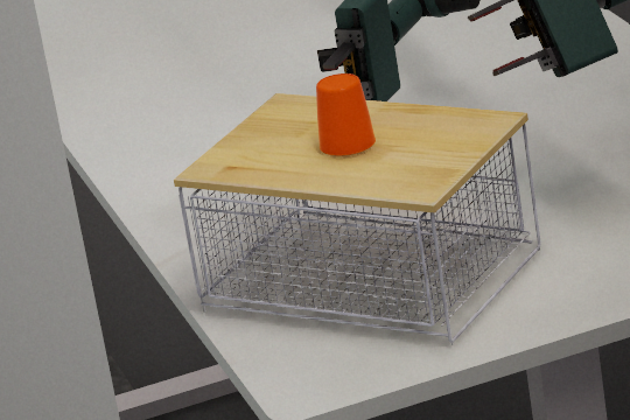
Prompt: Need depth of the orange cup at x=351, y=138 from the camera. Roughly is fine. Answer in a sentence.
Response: The depth is 3.3 meters.

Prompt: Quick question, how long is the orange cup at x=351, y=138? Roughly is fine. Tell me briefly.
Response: About 0.1 meters.

